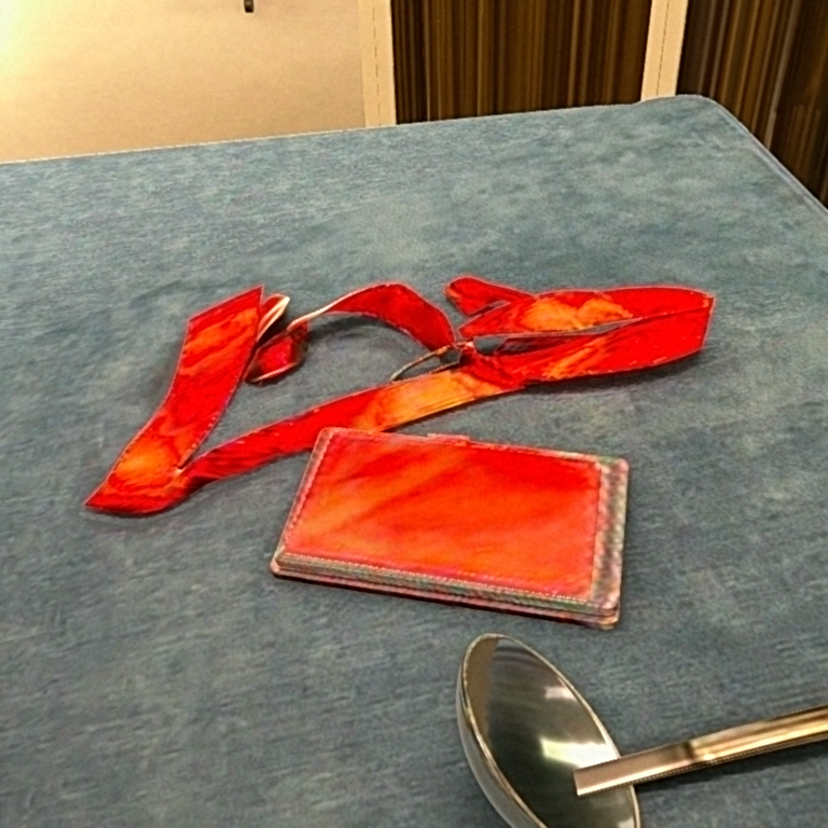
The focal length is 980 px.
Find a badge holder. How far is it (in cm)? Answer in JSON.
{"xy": [401, 544], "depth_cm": 36.5}
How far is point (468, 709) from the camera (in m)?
0.26
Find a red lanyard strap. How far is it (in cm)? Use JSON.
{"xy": [147, 460], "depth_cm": 41.6}
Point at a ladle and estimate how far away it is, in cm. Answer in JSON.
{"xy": [556, 768], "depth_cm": 29.8}
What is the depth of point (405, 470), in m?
0.40
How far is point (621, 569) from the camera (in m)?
0.35
